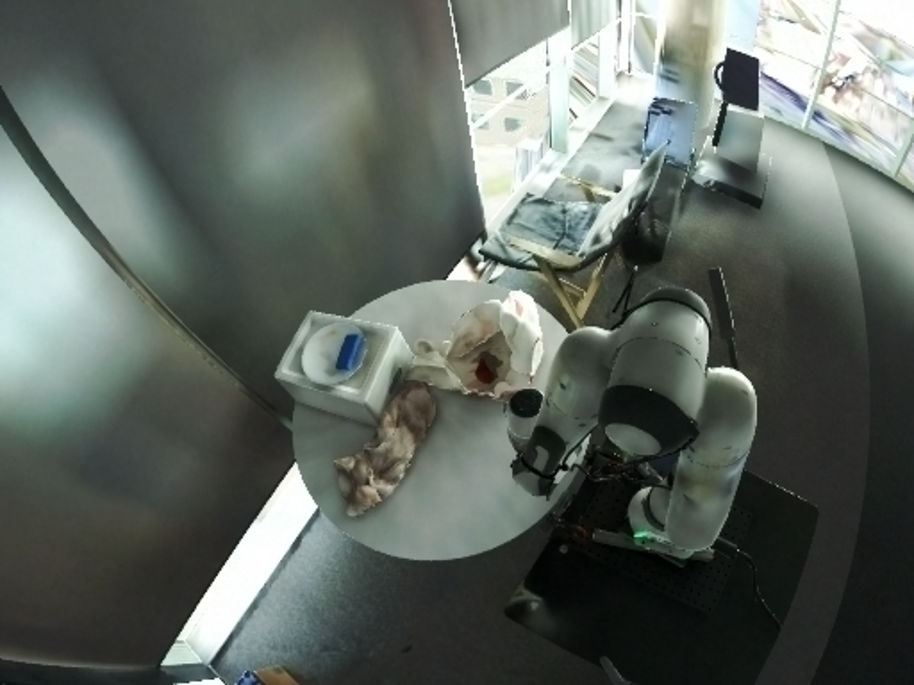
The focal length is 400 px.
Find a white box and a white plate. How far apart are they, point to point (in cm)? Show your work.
White box: at (382, 366), depth ≈ 118.5 cm
White plate: at (315, 366), depth ≈ 121.2 cm
Offset in the image plane ≈ 22.7 cm
Depth offset = 121.2 - 118.5 = 2.7 cm
Straight-line distance = √(offset in the image plane² + depth offset²) = √(22.7² + 2.7²) = 22.9 cm
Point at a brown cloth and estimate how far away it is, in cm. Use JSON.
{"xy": [391, 445], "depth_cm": 114.6}
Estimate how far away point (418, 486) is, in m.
1.114
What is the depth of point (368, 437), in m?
1.221
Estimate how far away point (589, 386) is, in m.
0.479
